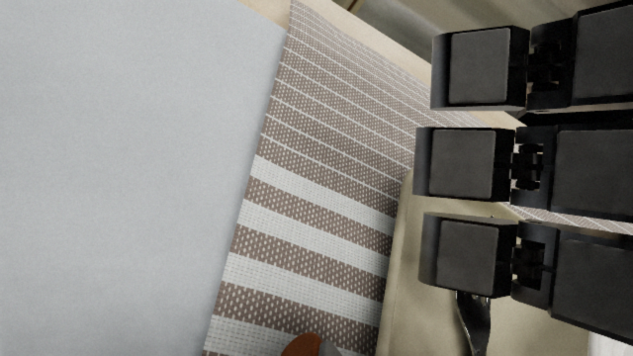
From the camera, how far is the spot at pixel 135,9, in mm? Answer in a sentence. The image puts the spot at pixel 135,9 at a depth of 172 millimetres.
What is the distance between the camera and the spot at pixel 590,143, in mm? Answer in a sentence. The spot at pixel 590,143 lies at roughly 121 millimetres from the camera.
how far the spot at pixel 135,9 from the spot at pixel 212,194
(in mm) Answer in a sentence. The estimated distance from the spot at pixel 212,194 to the spot at pixel 135,9 is 96 millimetres.
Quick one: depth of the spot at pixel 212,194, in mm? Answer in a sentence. The spot at pixel 212,194 sits 149 millimetres from the camera.
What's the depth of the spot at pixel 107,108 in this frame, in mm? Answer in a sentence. The depth of the spot at pixel 107,108 is 143 millimetres.
